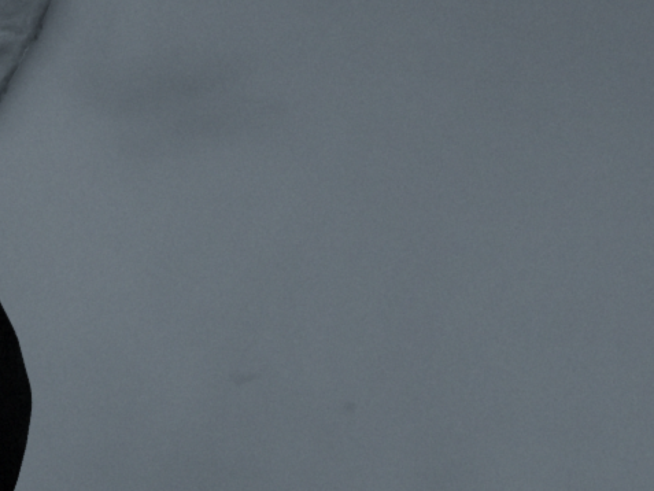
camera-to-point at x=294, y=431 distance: 33 centimetres
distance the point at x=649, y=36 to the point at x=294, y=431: 18 centimetres
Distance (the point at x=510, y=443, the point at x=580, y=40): 14 centimetres
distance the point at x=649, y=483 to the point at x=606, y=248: 7 centimetres
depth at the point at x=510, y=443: 33 centimetres
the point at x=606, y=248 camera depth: 34 centimetres
